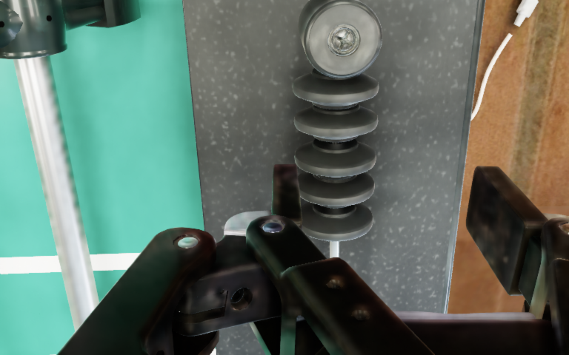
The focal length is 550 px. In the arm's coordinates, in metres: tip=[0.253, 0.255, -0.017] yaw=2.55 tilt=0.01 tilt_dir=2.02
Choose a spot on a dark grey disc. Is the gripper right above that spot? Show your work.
Dark grey disc: at (319, 162)
Spot straight below the gripper: (352, 124)
Gap right in the image: about -0.017 m
Gap up in the image: about -0.004 m
Image right, in the arm's axes = (cos(yaw), sin(yaw)) = (cos(2.55), sin(2.55)) = (-0.830, 0.558)
Image up, in the arm's axes = (-sin(yaw), cos(yaw)) = (-0.558, -0.830)
Move = gap right * image right + gap up * image up = -0.017 * (-0.830, 0.558) + (-0.004) * (-0.558, -0.830) = (0.016, -0.006) m
Target = tip + move = (0.253, 0.255) + (0.016, -0.006) = (0.269, 0.249) m
Distance to move = sqrt(0.016^2 + (-0.006)^2) = 0.017 m
Lined up (within 0.02 m)? 0.017 < 0.02, so yes
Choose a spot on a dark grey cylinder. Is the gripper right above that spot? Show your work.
Dark grey cylinder: at (333, 37)
Spot straight below the gripper: (352, 124)
Gap right in the image: about -0.014 m
Gap up in the image: about 0.042 m
Image right, in the arm's axes = (cos(yaw), sin(yaw)) = (cos(2.55), sin(2.55)) = (-0.830, 0.558)
Image up, in the arm's axes = (-sin(yaw), cos(yaw)) = (-0.558, -0.830)
Move = gap right * image right + gap up * image up = -0.014 * (-0.830, 0.558) + 0.042 * (-0.558, -0.830) = (-0.012, -0.043) m
Target = tip + move = (0.253, 0.255) + (-0.012, -0.043) = (0.241, 0.212) m
Distance to move = sqrt((-0.012)^2 + (-0.043)^2) = 0.045 m
Lined up (within 0.02 m)? 0.045 >= 0.02, so no
